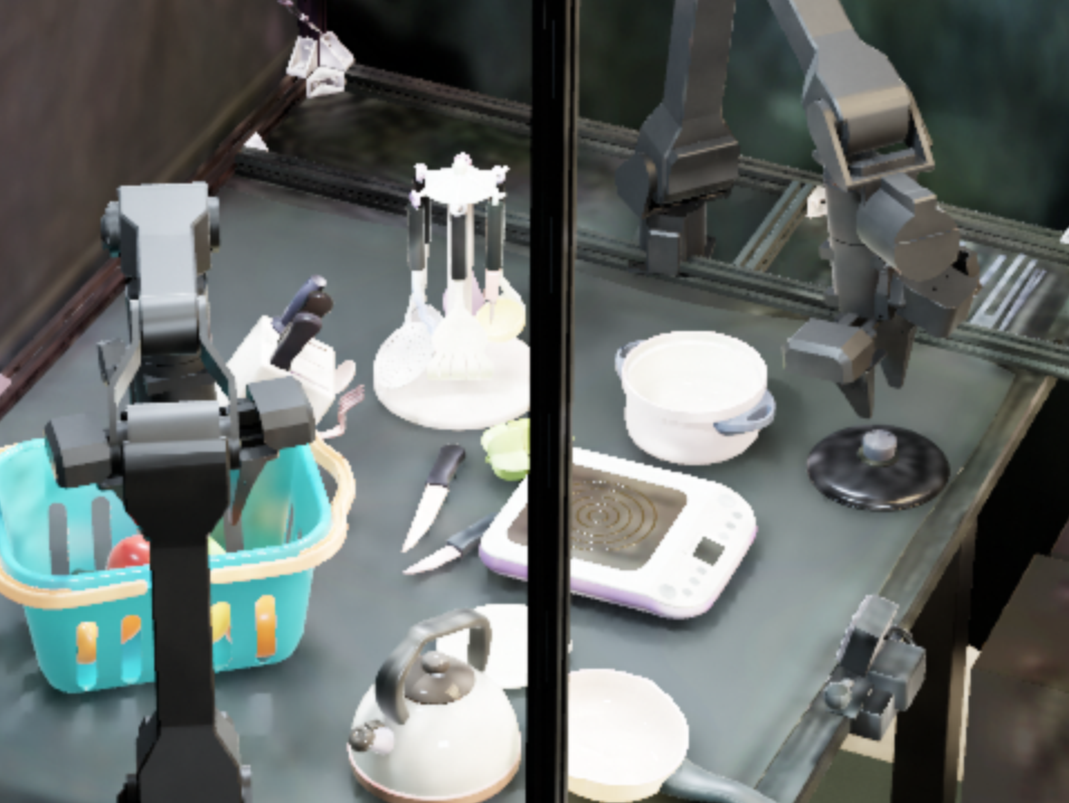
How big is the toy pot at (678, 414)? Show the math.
Actual size: about 11.3 cm
Edges: (626, 410), (766, 383)
Apparent size = sqrt((766 - 626)^2 + (410 - 383)^2) = 143 px
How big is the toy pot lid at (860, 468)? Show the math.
Actual size: about 11.3 cm
Edges: (807, 468), (949, 468)
Apparent size = 949 - 807 = 142 px
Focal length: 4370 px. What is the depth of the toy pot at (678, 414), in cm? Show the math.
Depth = focal length * actual size / apparent size = 4370 * 11.3 / 143 = 345.3 cm
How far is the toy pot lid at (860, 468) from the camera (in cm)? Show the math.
Depth = focal length * actual size / apparent size = 4370 * 11.3 / 142 = 347.8 cm
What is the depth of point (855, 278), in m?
3.350
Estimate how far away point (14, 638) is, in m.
3.242
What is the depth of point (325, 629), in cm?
326.3
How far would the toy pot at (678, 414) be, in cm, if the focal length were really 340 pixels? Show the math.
Depth = focal length * actual size / apparent size = 340 * 11.3 / 143 = 26.9 cm
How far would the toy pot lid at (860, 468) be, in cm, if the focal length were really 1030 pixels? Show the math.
Depth = focal length * actual size / apparent size = 1030 * 11.3 / 142 = 82.0 cm
